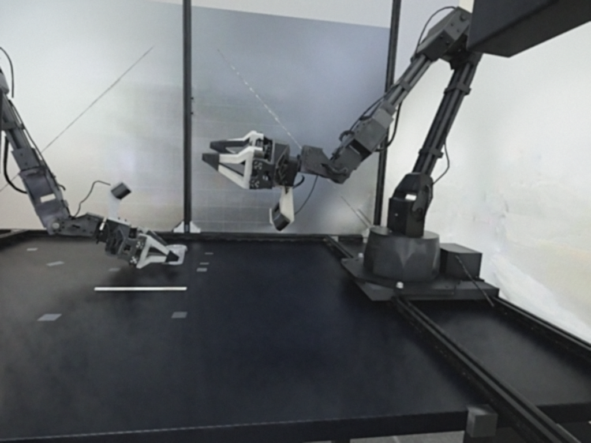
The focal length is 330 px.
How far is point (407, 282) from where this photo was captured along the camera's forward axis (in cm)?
54.5

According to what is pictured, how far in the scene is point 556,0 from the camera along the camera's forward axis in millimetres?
69

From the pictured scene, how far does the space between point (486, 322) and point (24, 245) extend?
1011 millimetres

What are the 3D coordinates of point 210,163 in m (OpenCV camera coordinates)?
(-0.132, -0.090, 0.513)

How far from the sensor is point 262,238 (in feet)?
3.26

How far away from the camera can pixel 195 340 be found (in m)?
0.41

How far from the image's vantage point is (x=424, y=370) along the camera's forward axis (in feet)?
1.20

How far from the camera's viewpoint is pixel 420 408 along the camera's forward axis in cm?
30.4

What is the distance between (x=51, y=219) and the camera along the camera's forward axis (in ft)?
1.94

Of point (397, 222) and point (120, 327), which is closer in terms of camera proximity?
point (120, 327)

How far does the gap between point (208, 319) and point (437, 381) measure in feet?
0.97

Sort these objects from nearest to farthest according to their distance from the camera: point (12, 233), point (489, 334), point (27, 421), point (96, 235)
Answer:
point (27, 421) < point (489, 334) < point (96, 235) < point (12, 233)

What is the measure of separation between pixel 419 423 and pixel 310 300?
270 millimetres

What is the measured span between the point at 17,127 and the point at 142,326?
418mm

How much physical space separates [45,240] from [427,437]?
1.42 m

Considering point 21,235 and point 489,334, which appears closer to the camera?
point 489,334

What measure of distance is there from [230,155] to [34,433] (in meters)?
0.38

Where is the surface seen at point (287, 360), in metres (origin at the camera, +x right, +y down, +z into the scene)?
(-0.009, 0.156, 0.371)

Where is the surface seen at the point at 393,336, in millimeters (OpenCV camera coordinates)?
(130, 152, 438)

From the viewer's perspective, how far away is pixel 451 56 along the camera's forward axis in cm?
59.3

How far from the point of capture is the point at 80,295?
52.5 cm

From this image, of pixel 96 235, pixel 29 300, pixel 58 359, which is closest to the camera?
pixel 58 359

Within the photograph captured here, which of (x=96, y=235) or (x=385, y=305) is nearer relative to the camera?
(x=385, y=305)
